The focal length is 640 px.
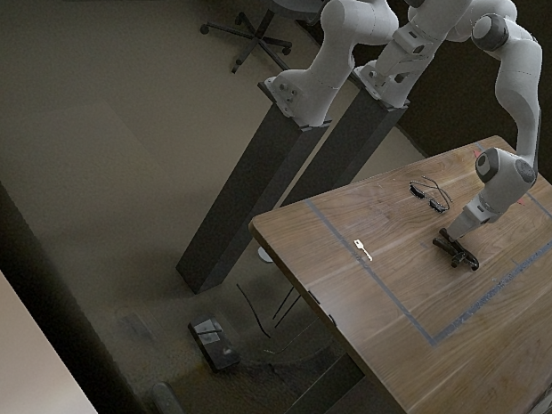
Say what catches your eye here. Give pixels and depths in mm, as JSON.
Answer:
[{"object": "black grip trainer", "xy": [456, 256], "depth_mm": 1806}, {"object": "glasses", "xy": [414, 191], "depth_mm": 1976}]

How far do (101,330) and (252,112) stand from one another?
1.710 meters

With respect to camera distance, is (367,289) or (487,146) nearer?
(367,289)

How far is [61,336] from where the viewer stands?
6.789ft

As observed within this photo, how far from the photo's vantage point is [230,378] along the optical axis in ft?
7.425

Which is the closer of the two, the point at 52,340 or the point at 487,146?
the point at 52,340

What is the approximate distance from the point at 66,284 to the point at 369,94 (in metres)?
1.265

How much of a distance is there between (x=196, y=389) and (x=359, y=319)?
911 millimetres

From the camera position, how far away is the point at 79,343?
2.084 meters

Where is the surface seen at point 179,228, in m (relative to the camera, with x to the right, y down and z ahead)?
(-0.401, 0.089, 2.648)

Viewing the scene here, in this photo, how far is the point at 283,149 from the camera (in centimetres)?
198.7

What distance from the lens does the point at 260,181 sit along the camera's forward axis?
208.3cm

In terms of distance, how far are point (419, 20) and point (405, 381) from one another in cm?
81.2

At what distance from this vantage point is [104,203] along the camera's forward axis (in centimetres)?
254.8

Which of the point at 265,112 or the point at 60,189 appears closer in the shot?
the point at 60,189

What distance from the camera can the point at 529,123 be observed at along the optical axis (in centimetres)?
179.7

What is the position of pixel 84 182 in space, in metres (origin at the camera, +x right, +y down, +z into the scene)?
(-0.776, -0.101, 2.575)

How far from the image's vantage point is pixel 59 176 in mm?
2532
